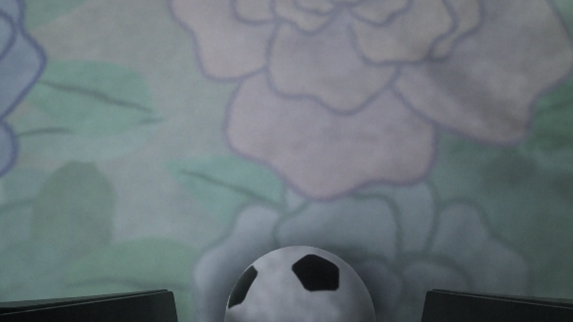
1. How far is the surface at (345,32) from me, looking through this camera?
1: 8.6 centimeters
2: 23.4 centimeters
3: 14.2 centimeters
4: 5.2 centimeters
3: 14.2 centimeters
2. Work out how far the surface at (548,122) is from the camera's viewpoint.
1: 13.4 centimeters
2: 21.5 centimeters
1: 13.4 centimeters
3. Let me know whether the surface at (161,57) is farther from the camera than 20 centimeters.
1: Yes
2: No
2: No
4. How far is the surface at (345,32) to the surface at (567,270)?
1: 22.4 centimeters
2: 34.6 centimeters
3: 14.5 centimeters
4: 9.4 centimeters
4: 9.4 centimeters
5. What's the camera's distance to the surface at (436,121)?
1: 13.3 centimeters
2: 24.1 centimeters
1: 13.3 centimeters
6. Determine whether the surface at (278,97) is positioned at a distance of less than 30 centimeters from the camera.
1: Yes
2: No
1: Yes
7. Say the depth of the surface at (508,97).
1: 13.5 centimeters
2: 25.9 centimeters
1: 13.5 centimeters
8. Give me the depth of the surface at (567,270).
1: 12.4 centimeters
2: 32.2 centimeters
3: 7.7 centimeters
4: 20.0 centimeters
1: 12.4 centimeters
